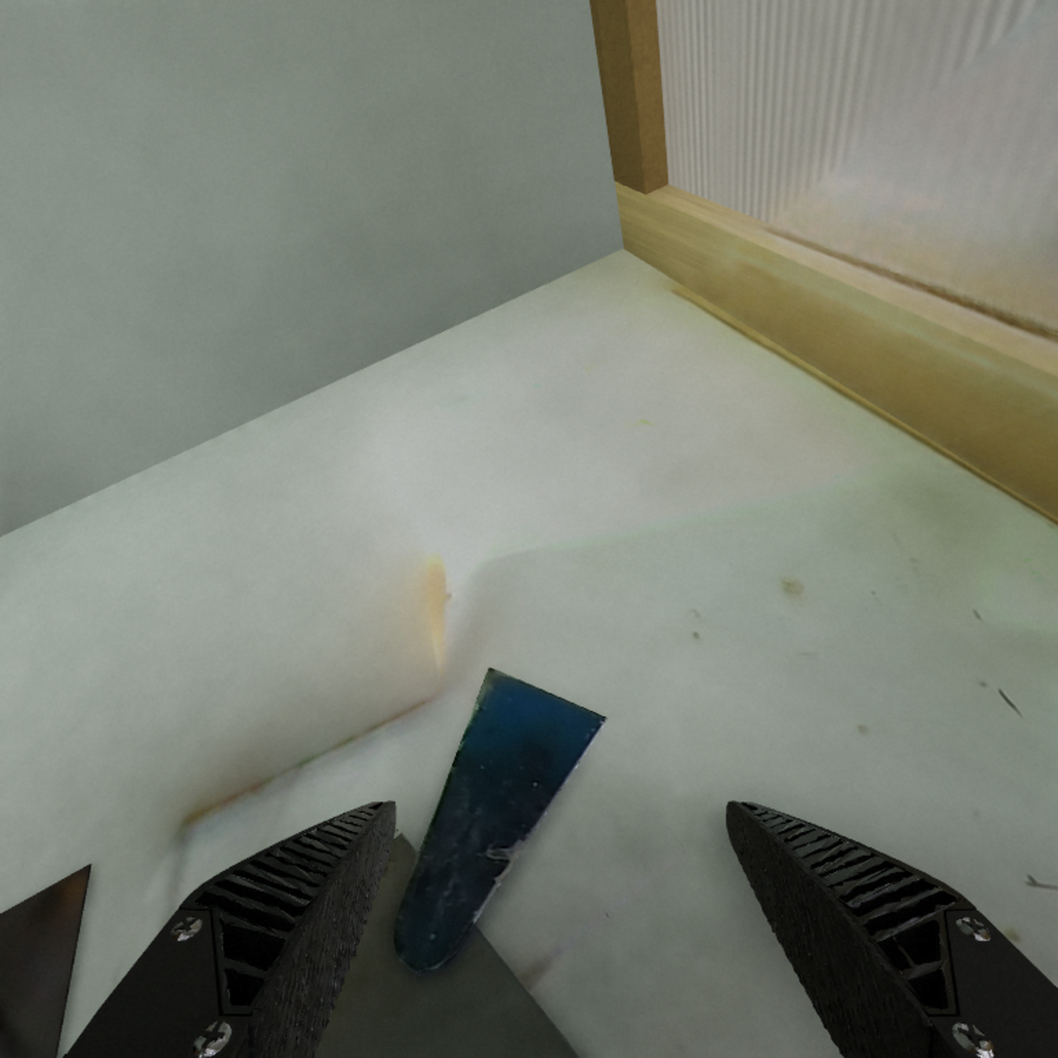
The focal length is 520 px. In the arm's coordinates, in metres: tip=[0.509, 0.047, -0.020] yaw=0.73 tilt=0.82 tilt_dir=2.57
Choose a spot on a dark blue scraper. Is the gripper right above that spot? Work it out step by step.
Dark blue scraper: at (462, 854)
Where the gripper would land: (577, 801)
Gap right in the image ≈ -0.042 m
Gap up in the image ≈ -0.015 m
Image right, in the arm's axes = (cos(yaw), sin(yaw)) = (cos(0.73), sin(0.73)) = (0.745, 0.667)
Image up, in the arm's axes = (-sin(yaw), cos(yaw)) = (-0.667, 0.745)
Move = gap right * image right + gap up * image up = -0.042 * (0.745, 0.667) + (-0.015) * (-0.667, 0.745) = (-0.021, -0.039) m
Target = tip + move = (0.509, 0.047) + (-0.021, -0.039) = (0.488, 0.008) m
Length of the move = sqrt((-0.021)^2 + (-0.039)^2) = 0.044 m
Lined up (within 0.02 m)? 0.044 >= 0.02, so no
